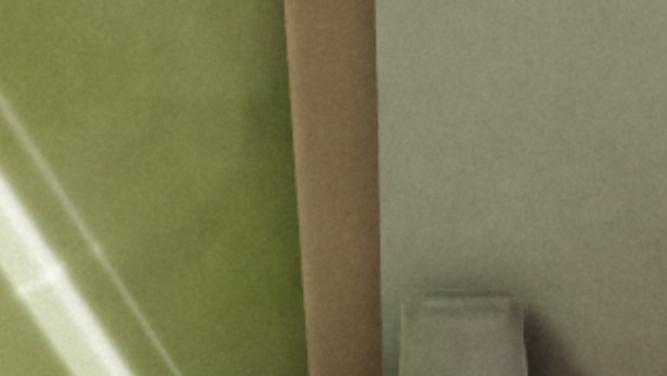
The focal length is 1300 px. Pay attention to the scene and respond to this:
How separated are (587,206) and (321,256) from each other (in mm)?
19

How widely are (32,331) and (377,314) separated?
0.025 m

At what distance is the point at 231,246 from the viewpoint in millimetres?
93

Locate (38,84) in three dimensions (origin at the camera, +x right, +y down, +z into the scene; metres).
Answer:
(-0.020, -0.007, 0.091)

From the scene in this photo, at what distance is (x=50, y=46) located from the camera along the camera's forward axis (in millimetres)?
90

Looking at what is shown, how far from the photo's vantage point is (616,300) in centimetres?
8.8

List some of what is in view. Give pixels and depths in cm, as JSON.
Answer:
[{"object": "pinkish-brown folder", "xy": [321, 17], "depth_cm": 8.5}]

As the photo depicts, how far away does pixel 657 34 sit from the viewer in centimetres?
8.3

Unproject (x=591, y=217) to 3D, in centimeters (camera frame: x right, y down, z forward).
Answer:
(1.7, 0.2, 8.7)

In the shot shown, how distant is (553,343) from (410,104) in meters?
0.020

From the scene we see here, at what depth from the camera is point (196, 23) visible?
88mm

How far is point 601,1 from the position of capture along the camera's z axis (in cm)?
8.2

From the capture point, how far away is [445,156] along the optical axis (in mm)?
86

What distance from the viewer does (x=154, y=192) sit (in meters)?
0.092
